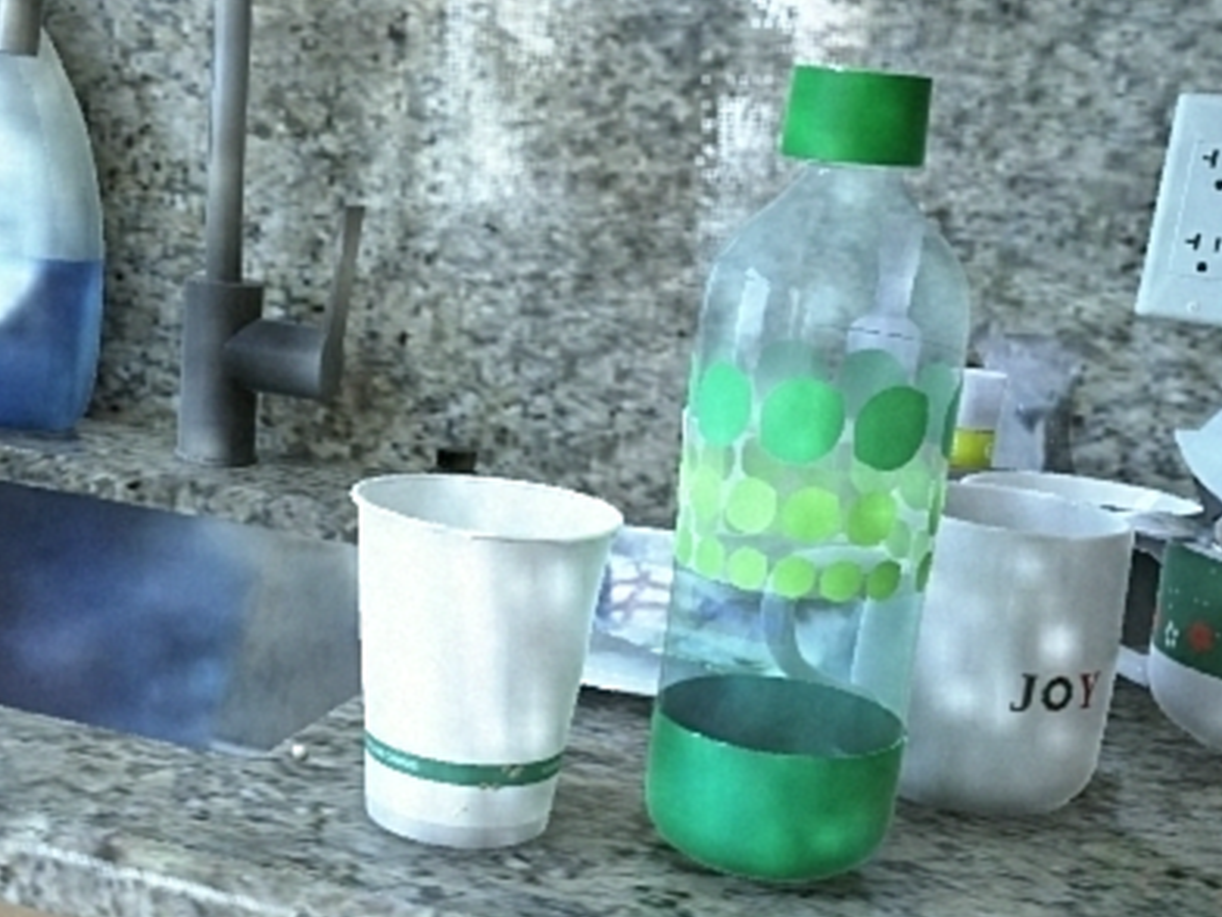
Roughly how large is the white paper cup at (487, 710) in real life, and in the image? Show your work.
Actual size ≈ 13.0 cm
Opposite edges: (487, 477), (487, 847)
Apparent size = 847 − 477 = 370 px
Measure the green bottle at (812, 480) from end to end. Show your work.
Actual size ≈ 22.1 cm
Opposite edges: (760, 878), (855, 162)
Apparent size = √((855 − 760)² + (878 − 162)²) = 722 px
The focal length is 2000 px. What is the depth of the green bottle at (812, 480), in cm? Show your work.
Depth = focal length × actual size ÷ apparent size = 2000 × 22.1 ÷ 722 = 61.2 cm
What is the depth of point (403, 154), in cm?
116.2
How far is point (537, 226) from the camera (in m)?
1.149
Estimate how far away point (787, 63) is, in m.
1.080
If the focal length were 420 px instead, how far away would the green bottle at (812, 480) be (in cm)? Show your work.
Depth = focal length × actual size ÷ apparent size = 420 × 22.1 ÷ 722 = 12.9 cm
